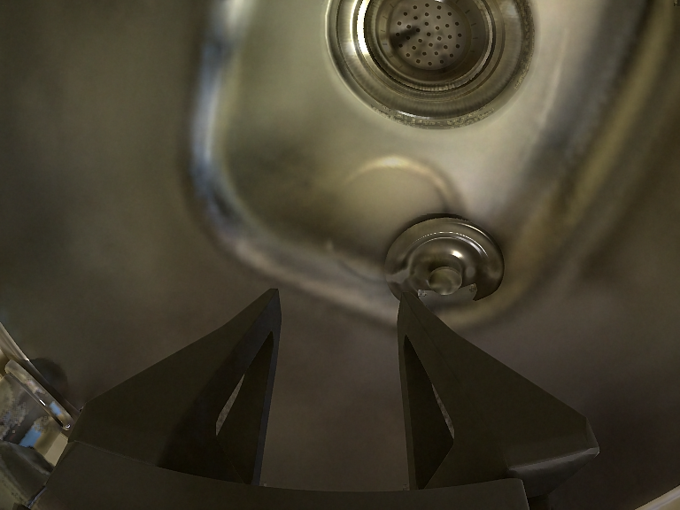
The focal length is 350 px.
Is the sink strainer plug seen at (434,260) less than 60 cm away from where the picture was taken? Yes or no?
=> Yes.
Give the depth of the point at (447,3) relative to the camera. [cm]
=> About 18.8 cm.
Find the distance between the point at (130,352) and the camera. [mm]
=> 165 mm.
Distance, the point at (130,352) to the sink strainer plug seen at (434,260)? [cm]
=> Roughly 20.3 cm.
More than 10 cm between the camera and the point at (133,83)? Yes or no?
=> Yes.
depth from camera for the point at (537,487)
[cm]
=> 4.5 cm.
